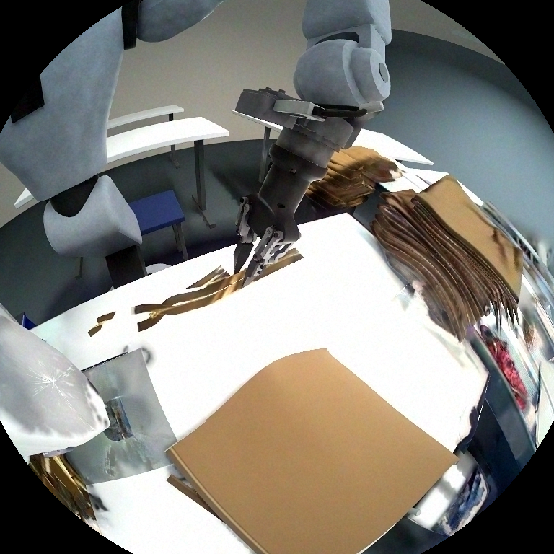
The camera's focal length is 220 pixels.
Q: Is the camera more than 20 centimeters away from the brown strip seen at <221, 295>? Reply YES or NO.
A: YES.
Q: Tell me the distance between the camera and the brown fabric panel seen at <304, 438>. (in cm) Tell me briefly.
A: Looks like 22 centimeters.
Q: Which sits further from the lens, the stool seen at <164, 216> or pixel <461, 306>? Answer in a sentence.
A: That would be the stool seen at <164, 216>.
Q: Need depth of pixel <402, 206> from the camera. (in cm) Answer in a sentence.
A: That's 42 centimeters.
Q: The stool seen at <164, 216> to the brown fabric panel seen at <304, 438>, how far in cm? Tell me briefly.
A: roughly 99 centimeters
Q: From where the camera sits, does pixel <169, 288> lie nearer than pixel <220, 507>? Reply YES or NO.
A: NO.
